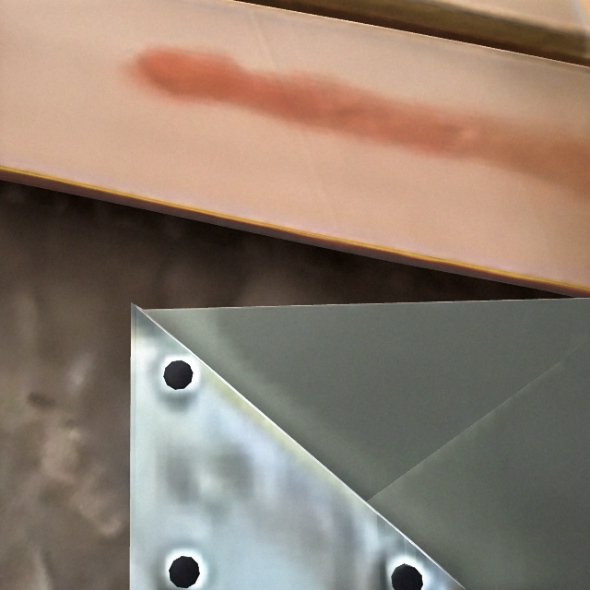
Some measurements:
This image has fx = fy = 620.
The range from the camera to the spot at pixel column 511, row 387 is 75 mm.
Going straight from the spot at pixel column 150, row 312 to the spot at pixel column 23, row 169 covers 84 mm.
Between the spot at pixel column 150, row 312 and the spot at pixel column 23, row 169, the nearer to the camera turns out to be the spot at pixel column 150, row 312.
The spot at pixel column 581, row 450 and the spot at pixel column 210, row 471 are 44 mm apart.
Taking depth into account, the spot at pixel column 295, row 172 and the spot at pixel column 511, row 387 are 77 mm apart.
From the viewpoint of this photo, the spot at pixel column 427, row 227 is 134 mm away.
